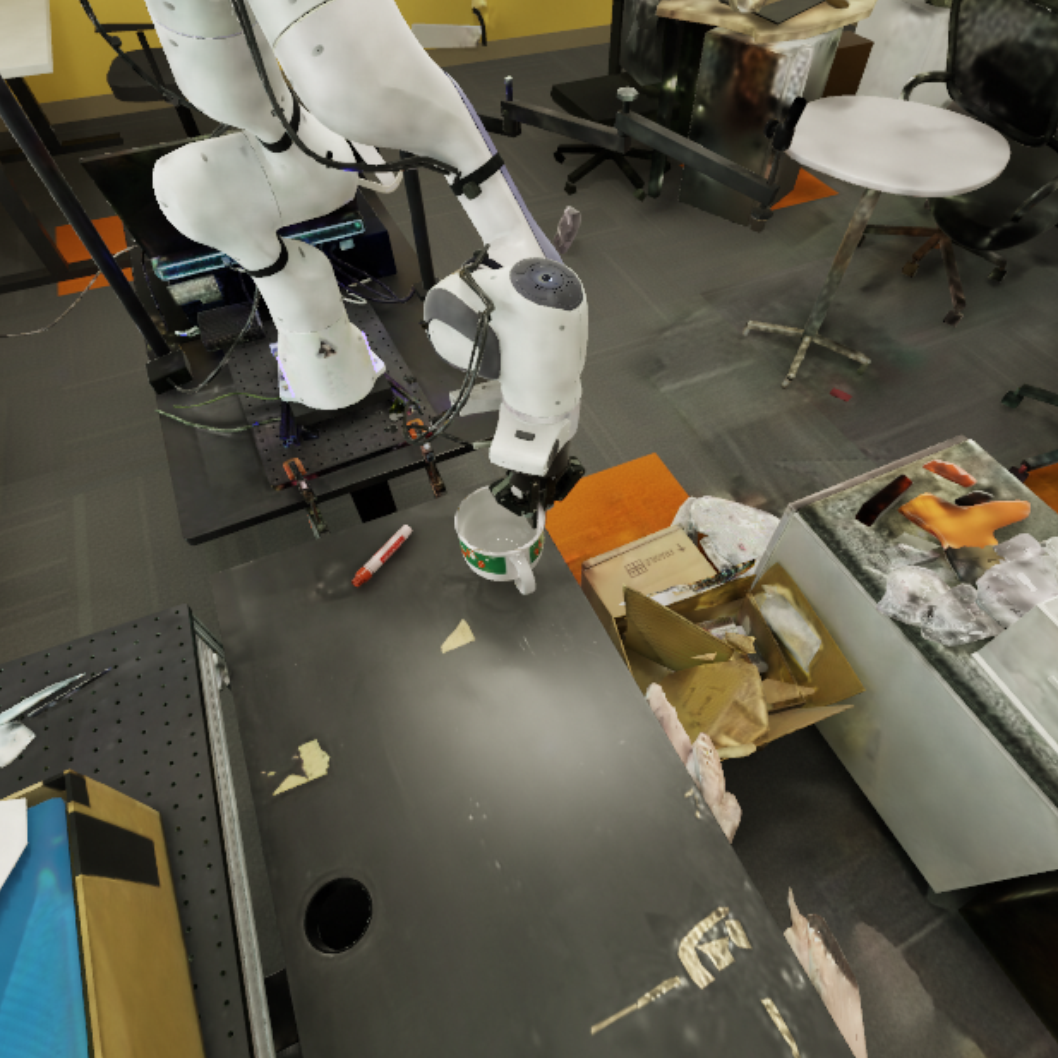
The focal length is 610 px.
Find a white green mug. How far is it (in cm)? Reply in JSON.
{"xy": [503, 532], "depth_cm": 89.9}
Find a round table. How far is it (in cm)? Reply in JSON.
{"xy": [916, 167], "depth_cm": 171.9}
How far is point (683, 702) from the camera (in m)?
1.181
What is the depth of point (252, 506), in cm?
100.3
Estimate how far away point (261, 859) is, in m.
1.384
